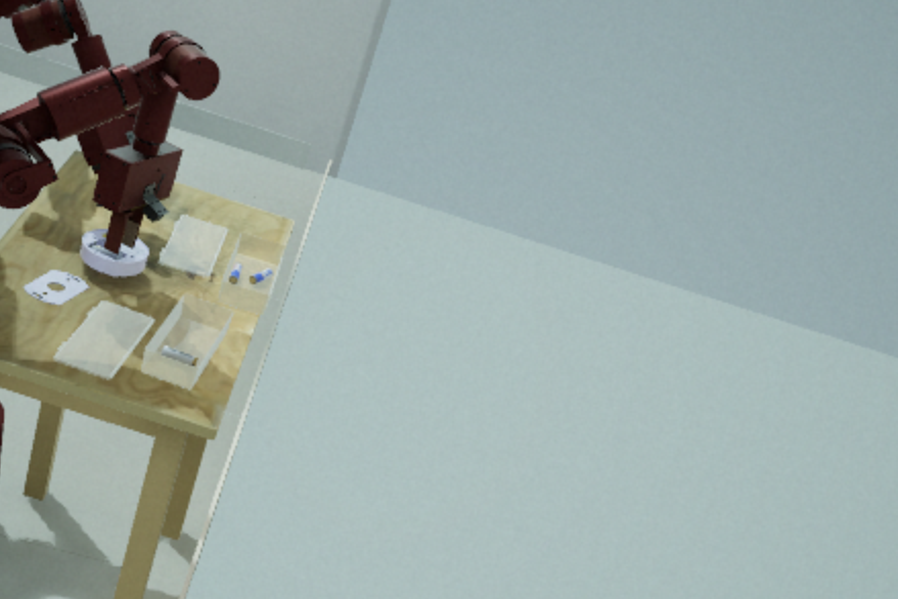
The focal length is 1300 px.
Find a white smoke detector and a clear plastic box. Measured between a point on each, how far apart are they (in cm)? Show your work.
White smoke detector: at (97, 236), depth ≈ 192.2 cm
Clear plastic box: at (207, 324), depth ≈ 188.0 cm
Difference across the image ≈ 21.6 cm
Depth difference = 192.2 - 188.0 = 4.2 cm
Straight-line distance = √(difference across the image² + depth difference²) = √(21.6² + 4.2²) = 22.0 cm
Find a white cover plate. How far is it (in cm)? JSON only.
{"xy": [52, 279], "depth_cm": 185.6}
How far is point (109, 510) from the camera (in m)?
2.576
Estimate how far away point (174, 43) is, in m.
1.697
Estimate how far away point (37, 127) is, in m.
1.664
